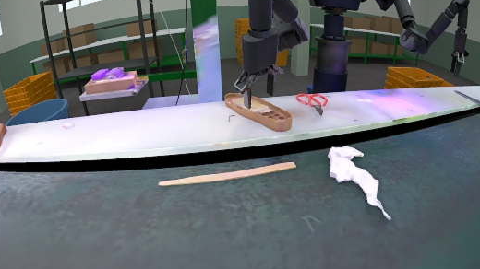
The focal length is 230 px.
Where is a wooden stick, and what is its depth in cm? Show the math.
Pixel: (240, 173)
Endpoints: (161, 185), (295, 165)
Apparent size = √((295 - 161)² + (185 - 165)²) = 135 px
Real size ≈ 30.2 cm
Distance = focal length × real size / apparent size = 230 × 30.2 / 135 = 51.5 cm
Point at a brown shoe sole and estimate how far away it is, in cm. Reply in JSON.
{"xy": [275, 113], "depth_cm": 60.2}
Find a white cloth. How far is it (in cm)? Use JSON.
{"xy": [340, 168], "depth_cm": 44.2}
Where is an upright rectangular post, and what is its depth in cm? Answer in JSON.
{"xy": [207, 86], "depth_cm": 84.9}
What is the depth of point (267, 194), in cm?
43.0
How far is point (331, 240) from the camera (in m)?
0.31
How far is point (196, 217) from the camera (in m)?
0.39
